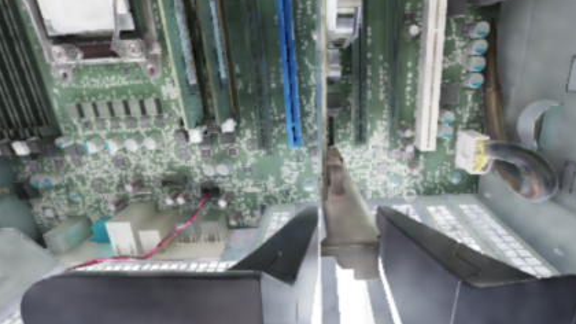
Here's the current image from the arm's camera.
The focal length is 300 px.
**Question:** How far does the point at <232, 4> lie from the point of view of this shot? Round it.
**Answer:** 0.18 m

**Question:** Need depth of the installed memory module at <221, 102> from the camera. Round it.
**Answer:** 0.17 m

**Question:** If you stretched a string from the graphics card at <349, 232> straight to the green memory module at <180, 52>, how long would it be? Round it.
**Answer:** 0.13 m

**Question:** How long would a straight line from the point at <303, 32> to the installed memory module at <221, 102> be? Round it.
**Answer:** 0.06 m

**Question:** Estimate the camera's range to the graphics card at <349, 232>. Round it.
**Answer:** 0.10 m

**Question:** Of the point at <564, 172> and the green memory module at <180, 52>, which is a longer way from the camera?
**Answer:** The green memory module at <180, 52>

